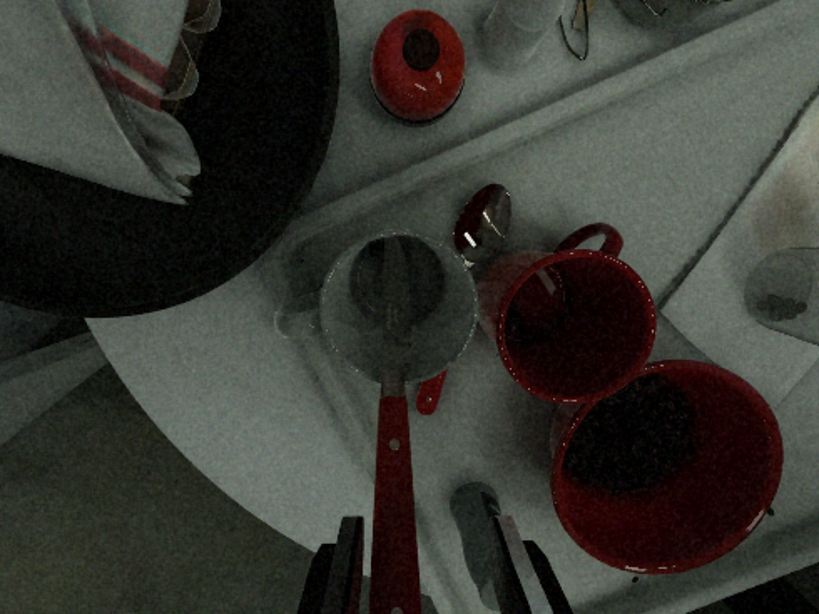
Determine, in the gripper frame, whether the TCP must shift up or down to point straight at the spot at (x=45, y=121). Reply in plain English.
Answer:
In the end effector's frame, the vertical direction toward the spot at (x=45, y=121) is up.
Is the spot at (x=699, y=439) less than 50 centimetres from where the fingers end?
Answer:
yes
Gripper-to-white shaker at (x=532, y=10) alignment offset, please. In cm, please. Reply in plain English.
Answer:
Jog 6.9 centimetres right and 22.8 centimetres up.
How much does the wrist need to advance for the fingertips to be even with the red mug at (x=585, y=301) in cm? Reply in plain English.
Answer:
About 13.3 centimetres.
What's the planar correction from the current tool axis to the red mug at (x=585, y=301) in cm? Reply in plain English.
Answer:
Go 13.0 centimetres right and 4.9 centimetres up.
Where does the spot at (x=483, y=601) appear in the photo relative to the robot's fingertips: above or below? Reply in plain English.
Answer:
The spot at (x=483, y=601) appears below the robot's fingertips in the photo.
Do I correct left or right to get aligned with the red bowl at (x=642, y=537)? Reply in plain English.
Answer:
right
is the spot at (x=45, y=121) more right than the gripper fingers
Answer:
no
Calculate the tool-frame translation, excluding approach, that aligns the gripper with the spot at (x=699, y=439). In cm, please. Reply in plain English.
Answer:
In the end effector's frame, pointing the fingers straight at the spot at (x=699, y=439) calls for a shift of 24.0 centimetres right and 7.0 centimetres down.
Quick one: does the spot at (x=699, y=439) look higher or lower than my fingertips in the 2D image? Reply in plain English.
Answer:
In the 2D image, the spot at (x=699, y=439) appears higher than the fingertips.
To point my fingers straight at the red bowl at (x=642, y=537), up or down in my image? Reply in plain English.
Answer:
It has to go down to point at the red bowl at (x=642, y=537).
